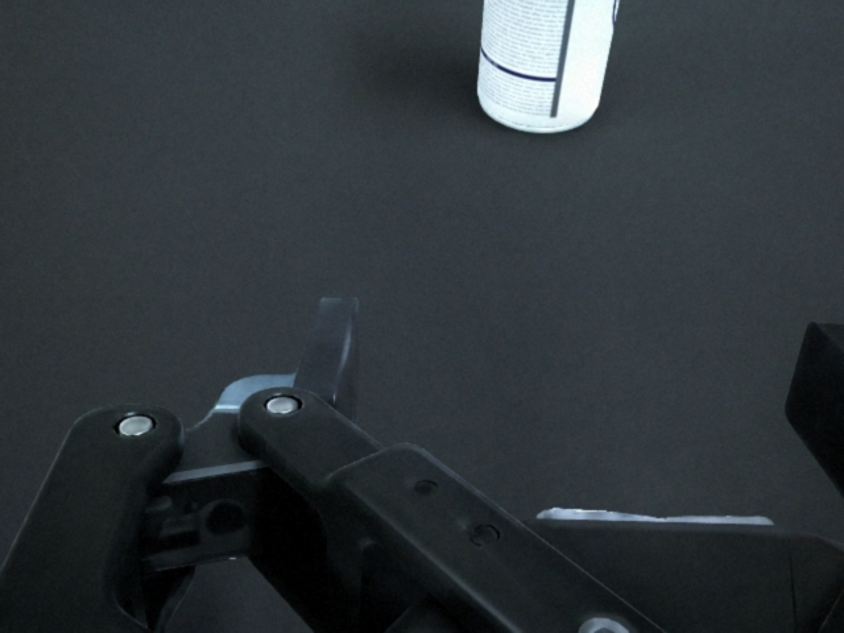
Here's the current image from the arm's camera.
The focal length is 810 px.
For a straight-on approach to the point at <124, 389>, what lateral and vertical repositioning does the gripper need first?
Options: left: 13.1 centimeters, down: 6.6 centimeters | right: 13.1 centimeters, down: 6.6 centimeters | left: 13.1 centimeters, up: 6.6 centimeters | right: 13.1 centimeters, up: 6.6 centimeters
left: 13.1 centimeters, down: 6.6 centimeters
For a straight-on approach to the point at <0, 410>, what lateral and vertical repositioning does the gripper need first?
Options: right: 16.9 centimeters, down: 6.8 centimeters | right: 16.9 centimeters, up: 6.8 centimeters | left: 16.9 centimeters, down: 6.8 centimeters | left: 16.9 centimeters, up: 6.8 centimeters
left: 16.9 centimeters, down: 6.8 centimeters
For a straight-on approach to the point at <653, 66>, what lateral and vertical repositioning does the gripper need first?
Options: left: 9.0 centimeters, up: 0.9 centimeters | right: 9.0 centimeters, up: 0.9 centimeters
right: 9.0 centimeters, up: 0.9 centimeters
What's the along-axis gap between the gripper tips and the point at <653, 66>?
Options: 29.1 centimeters | 5.0 centimeters | 9.0 centimeters | 16.2 centimeters
29.1 centimeters
How far ahead of the fingertips is the point at <0, 410>, measured along the gripper's pointing direction?
Options: 7.1 centimeters | 12.5 centimeters
7.1 centimeters
tcp to the point at <124, 389> along the approach axis, how far
Options: 8.0 centimeters | 4.2 centimeters
8.0 centimeters
